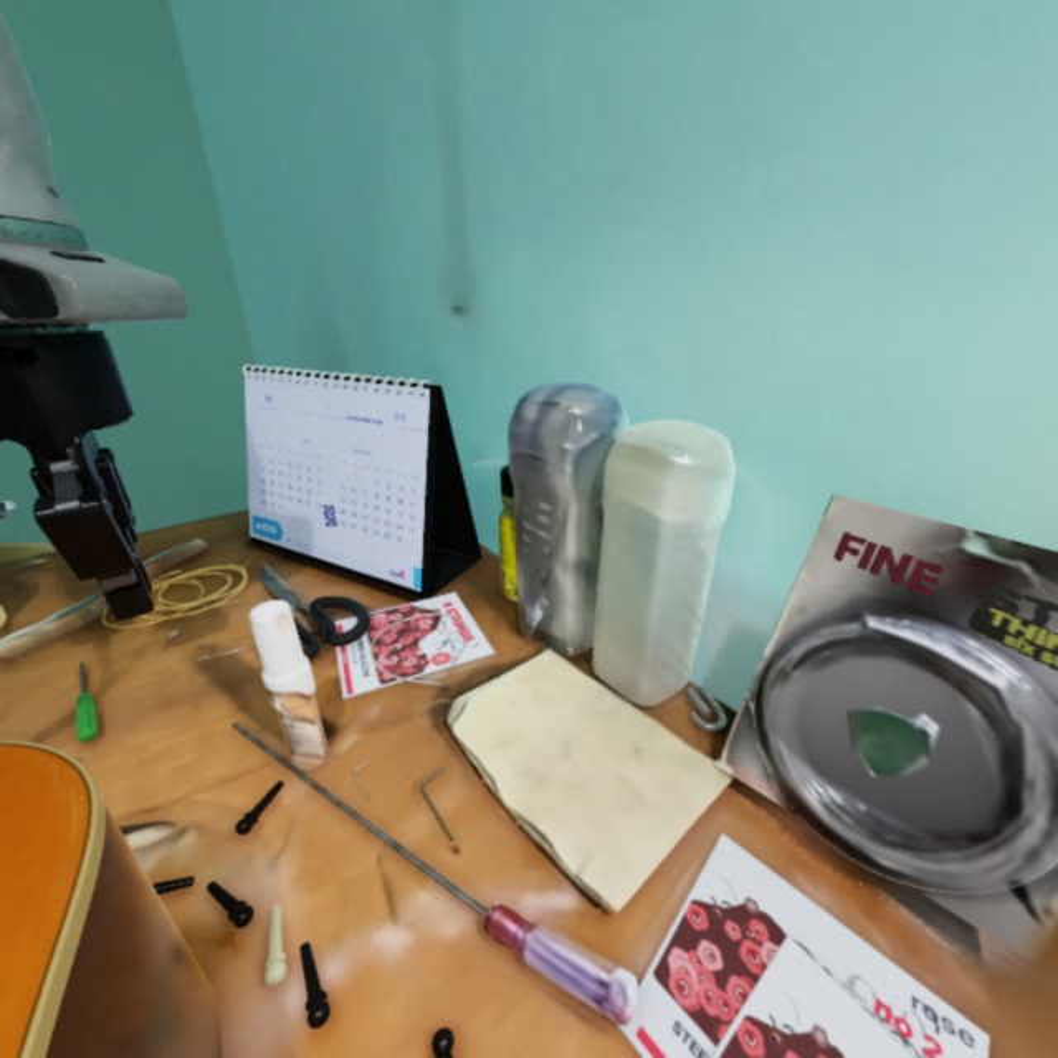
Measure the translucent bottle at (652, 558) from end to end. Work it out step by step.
Actual size ≈ 17.4 cm
Opposite edges: (625, 697), (680, 420)
Size in pixels = √((680 - 625)² + (697 - 420)²) = 282 px
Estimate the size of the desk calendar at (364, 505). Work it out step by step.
Actual size ≈ 18.8 cm
Opposite edges: (359, 375), (367, 581)
Size in pixels = √((367 - 359)² + (581 - 375)²) = 206 px
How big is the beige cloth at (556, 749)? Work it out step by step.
Actual size ≈ 13.9 cm
Opposite edges: (482, 685), (672, 848)
Size in pixels = √((672 - 482)² + (848 - 685)²) = 250 px
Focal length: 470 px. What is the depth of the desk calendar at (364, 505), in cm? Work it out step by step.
Depth = focal length · actual size / size in pixels = 470 · 18.8 / 206 = 42.9 cm
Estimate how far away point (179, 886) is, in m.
0.210
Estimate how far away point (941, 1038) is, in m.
0.164
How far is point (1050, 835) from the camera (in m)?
0.161
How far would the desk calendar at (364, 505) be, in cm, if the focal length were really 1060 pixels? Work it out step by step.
Depth = focal length · actual size / size in pixels = 1060 · 18.8 / 206 = 96.7 cm
